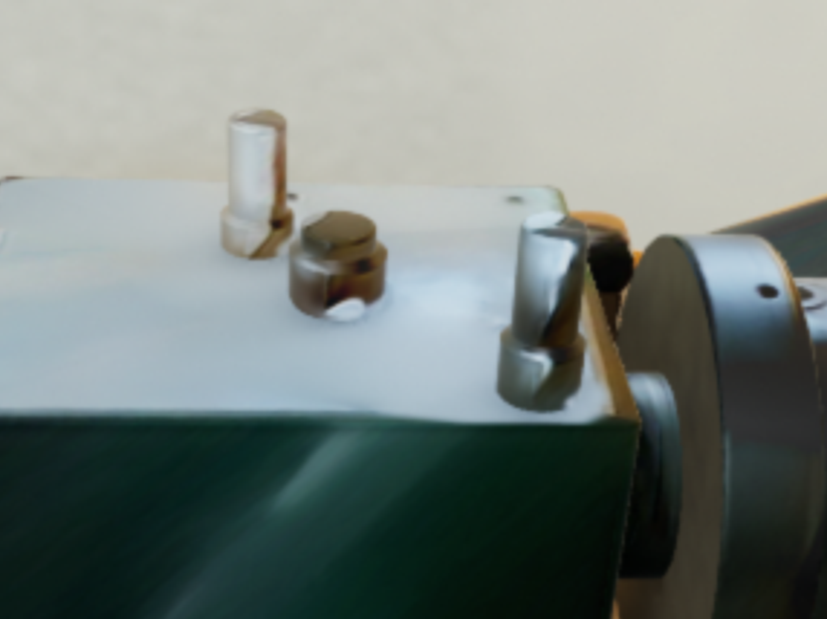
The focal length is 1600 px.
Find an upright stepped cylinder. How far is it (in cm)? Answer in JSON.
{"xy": [255, 206], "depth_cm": 59.2}
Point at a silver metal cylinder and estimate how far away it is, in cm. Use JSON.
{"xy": [539, 316], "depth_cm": 50.7}
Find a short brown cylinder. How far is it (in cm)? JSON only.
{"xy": [348, 273], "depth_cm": 55.5}
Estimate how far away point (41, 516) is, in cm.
52.1
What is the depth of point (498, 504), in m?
0.534
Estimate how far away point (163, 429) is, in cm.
50.7
